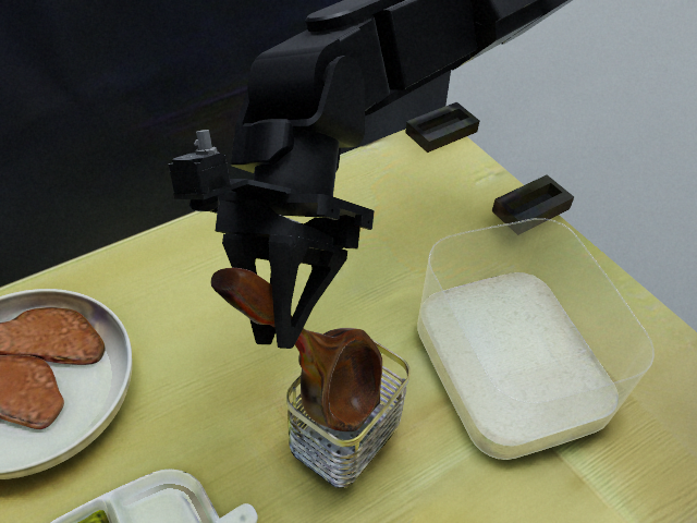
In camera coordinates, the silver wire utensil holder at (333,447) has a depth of 658 millimeters.
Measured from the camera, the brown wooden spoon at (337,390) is 594 millimeters away.
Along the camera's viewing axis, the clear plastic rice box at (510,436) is 624 millimeters out.
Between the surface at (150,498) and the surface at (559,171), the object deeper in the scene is the surface at (559,171).
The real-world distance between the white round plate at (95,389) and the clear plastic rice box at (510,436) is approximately 395 millimeters.
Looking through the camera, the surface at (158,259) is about 814 millimeters away.
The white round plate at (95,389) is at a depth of 690 millimeters.
